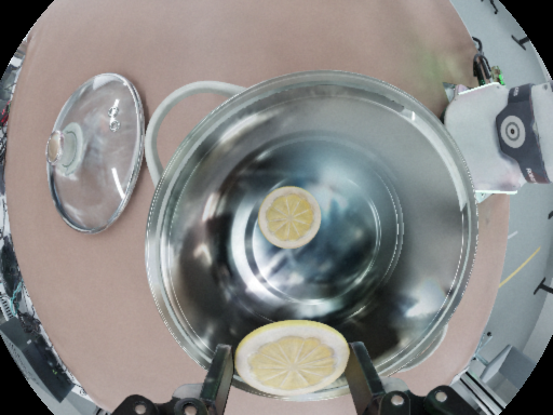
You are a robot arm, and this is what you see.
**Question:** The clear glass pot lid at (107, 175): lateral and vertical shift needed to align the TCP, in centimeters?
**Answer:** left: 21.1 cm / up: 10.7 cm

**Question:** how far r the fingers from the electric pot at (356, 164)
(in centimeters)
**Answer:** 17.2 cm

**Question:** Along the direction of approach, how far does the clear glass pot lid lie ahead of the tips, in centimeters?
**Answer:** 11.0 cm

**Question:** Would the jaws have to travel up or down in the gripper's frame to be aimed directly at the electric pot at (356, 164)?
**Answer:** up

